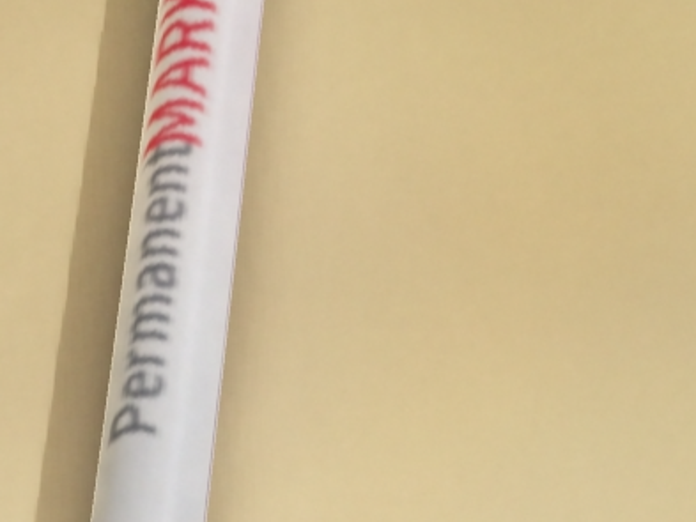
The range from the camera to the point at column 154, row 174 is 208 mm.
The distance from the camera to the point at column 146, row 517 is 194 mm.
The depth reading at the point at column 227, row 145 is 211 mm.
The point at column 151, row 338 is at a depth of 201 mm.
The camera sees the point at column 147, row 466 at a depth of 196 mm.
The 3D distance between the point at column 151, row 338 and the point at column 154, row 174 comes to 24 mm.
